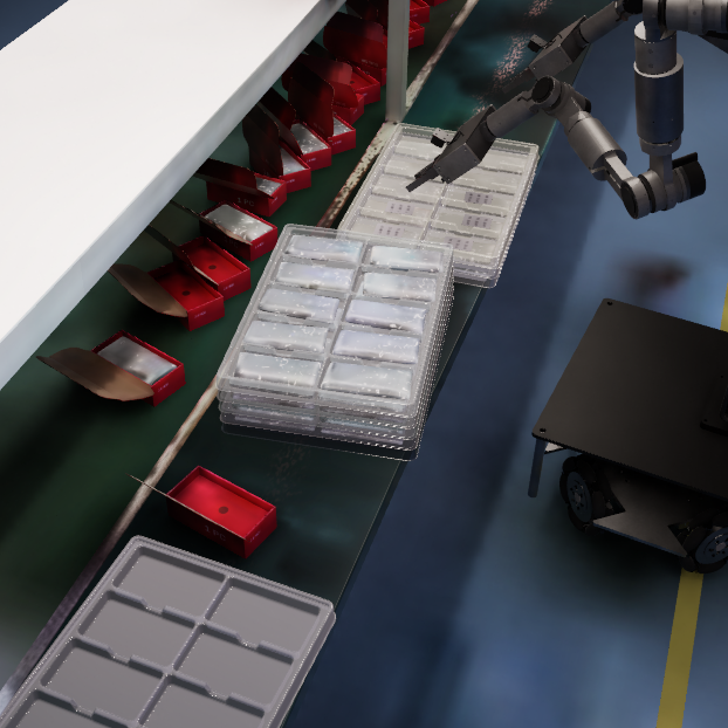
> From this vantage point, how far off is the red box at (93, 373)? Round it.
~1.7 m
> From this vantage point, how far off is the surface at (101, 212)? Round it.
~1.4 m
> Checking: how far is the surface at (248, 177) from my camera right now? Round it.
~2.0 m
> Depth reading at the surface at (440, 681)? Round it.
~2.2 m
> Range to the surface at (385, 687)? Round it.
~2.2 m
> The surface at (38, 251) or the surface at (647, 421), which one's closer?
the surface at (38, 251)
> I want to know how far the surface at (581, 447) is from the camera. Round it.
~2.2 m
